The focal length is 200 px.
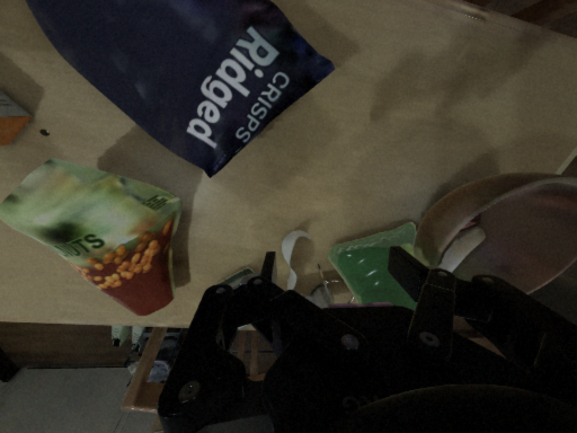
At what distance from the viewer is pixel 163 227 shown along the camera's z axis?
343mm

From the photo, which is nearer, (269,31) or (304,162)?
(269,31)

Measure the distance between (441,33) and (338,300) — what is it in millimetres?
565

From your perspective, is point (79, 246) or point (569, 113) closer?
point (79, 246)

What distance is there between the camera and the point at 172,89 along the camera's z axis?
24.2cm

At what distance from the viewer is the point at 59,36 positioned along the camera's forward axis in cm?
22.5

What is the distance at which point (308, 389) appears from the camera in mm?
60

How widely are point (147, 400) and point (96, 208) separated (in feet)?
1.982

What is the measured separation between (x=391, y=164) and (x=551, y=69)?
278 millimetres

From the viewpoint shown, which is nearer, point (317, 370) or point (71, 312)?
point (317, 370)

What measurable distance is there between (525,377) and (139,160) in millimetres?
455

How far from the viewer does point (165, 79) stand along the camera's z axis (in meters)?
0.239

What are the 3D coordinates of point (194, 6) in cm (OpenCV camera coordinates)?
(-9.8, -21.9, 21.1)

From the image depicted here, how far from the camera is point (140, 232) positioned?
0.315m

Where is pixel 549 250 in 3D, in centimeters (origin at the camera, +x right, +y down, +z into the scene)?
(50.0, 6.6, 39.0)

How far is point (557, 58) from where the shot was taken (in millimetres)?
324

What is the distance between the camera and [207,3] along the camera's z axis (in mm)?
213
